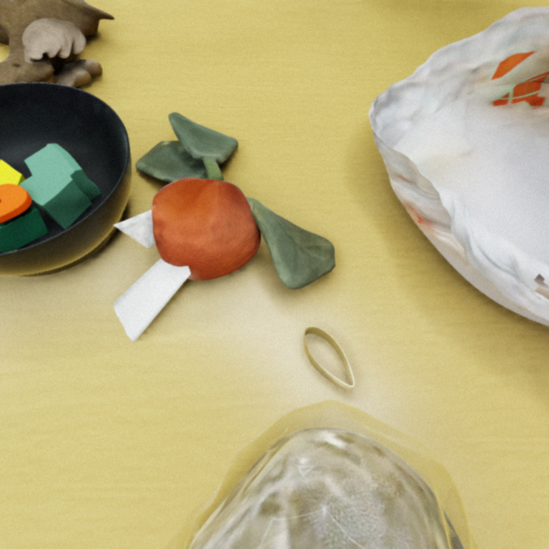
* **the plush vegetable seen at (x=216, y=235) distance to camera:** 30.6 centimetres
* **the loose rubber band seen at (x=327, y=375) physical width:** 2.3 centimetres
* **the loose rubber band seen at (x=327, y=375) longest dimension:** 5.3 centimetres
* **estimated depth of the loose rubber band seen at (x=327, y=375):** 31.2 centimetres
